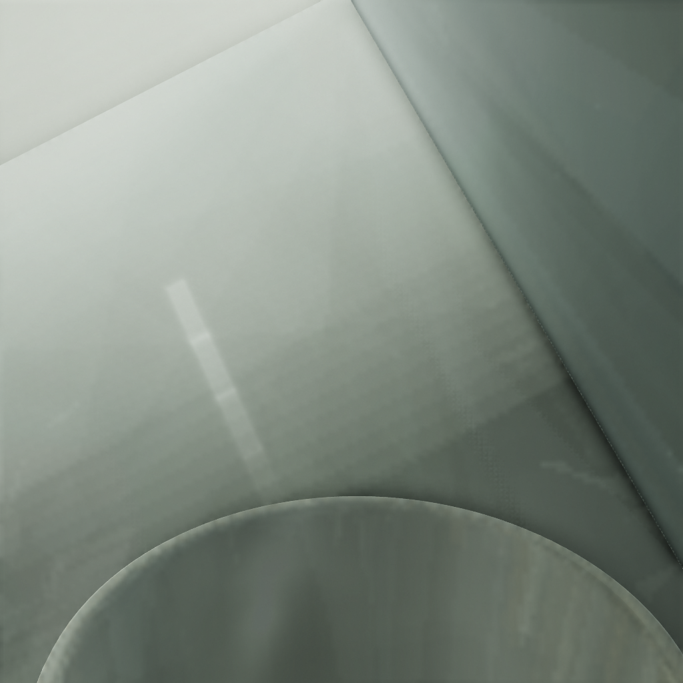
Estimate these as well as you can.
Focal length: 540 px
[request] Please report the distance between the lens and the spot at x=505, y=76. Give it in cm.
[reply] 10.8cm
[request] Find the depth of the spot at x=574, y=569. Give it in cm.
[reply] 9.7cm
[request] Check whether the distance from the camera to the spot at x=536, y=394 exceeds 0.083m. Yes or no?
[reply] yes
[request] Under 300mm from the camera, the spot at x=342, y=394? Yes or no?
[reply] yes
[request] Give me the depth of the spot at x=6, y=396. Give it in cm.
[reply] 17.5cm
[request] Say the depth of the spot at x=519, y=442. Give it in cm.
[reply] 15.1cm
